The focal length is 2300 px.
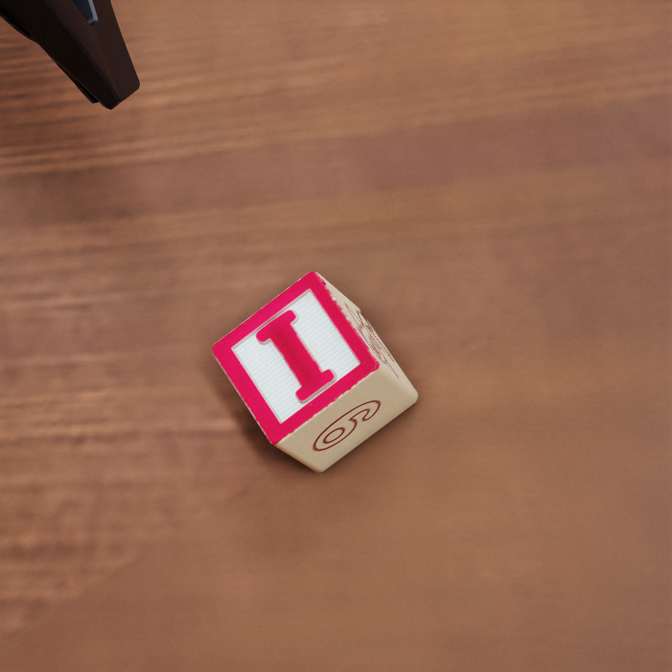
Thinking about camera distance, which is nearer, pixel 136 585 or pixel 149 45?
pixel 136 585

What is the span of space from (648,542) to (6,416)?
0.16 meters

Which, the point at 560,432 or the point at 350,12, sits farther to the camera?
the point at 350,12

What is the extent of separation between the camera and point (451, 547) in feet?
1.68

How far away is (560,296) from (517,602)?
0.229ft

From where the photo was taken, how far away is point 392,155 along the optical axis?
54.1 centimetres

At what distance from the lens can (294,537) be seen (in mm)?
524

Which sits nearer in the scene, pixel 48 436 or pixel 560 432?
pixel 560 432

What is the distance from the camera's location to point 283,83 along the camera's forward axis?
0.56 meters

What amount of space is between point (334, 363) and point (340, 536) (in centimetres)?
4.4

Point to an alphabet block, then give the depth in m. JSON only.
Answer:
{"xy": [308, 396], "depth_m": 0.499}

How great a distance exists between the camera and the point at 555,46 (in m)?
0.54

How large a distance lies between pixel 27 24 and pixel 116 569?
155 millimetres

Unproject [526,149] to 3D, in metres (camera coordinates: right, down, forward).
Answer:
(0.044, -0.043, 0.530)

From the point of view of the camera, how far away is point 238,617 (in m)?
0.52

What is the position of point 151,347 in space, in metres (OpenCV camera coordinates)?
(-0.044, 0.003, 0.549)

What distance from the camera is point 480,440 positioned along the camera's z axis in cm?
51.5

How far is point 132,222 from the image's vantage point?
560 millimetres
